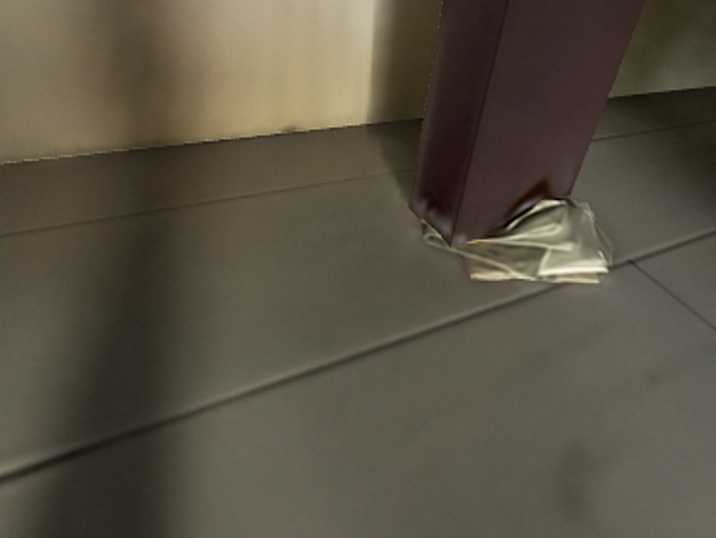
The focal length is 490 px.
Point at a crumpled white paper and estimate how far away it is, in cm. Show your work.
Pixel: (573, 254)
Edges: (424, 239), (609, 239)
Size in pixels = 609 - 424 = 185 px
Physical size ≈ 13.4 cm
Depth = focal length * physical size / size in pixels = 490 * 13.4 / 185 = 35.5 cm
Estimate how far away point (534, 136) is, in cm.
30.2
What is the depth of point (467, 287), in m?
0.298
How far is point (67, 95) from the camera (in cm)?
33.4
